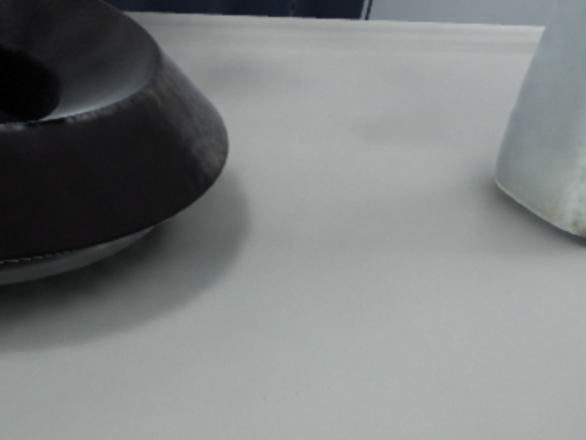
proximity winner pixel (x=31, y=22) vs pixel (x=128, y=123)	Pixel (x=128, y=123)
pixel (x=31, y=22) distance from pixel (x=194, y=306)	0.098 m
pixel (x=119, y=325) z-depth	0.210 m
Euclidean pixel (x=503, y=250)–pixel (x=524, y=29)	0.197 m
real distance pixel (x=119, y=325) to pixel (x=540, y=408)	0.085 m
